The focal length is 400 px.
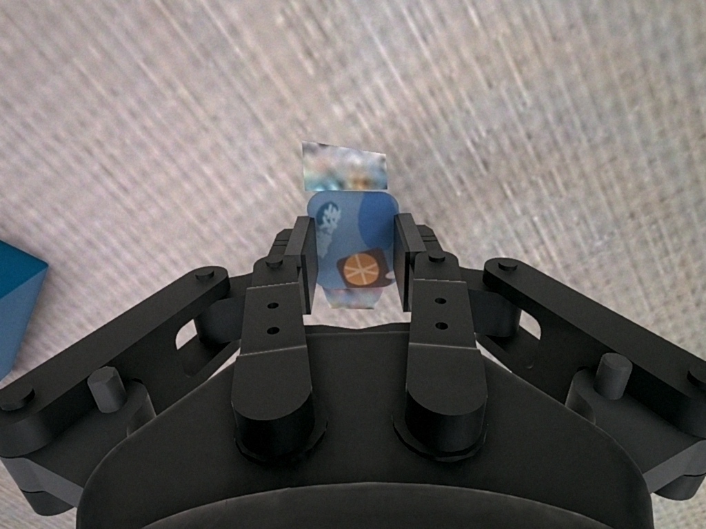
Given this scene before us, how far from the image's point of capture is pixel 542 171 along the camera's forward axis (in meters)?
0.206

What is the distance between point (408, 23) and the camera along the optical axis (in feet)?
0.577

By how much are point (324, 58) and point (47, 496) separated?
0.179 metres

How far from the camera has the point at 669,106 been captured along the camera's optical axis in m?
0.192

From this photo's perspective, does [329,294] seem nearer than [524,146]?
Yes

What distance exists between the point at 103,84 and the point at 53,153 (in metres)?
0.047

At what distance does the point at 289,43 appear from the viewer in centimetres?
17.9

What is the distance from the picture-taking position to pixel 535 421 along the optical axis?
0.211 feet

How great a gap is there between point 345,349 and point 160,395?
0.046 metres

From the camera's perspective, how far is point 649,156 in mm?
202

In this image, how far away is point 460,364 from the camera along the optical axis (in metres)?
0.064

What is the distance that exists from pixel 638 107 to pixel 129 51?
0.782 feet

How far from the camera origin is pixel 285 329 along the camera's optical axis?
0.078 m

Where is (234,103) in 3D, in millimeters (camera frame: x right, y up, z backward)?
(-57, 77, -191)

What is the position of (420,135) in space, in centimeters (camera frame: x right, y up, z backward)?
(3.4, 6.4, -19.8)

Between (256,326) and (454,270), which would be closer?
(256,326)

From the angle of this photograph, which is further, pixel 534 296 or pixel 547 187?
pixel 547 187

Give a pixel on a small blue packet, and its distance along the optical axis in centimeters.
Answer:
[365, 240], 15.2 centimeters
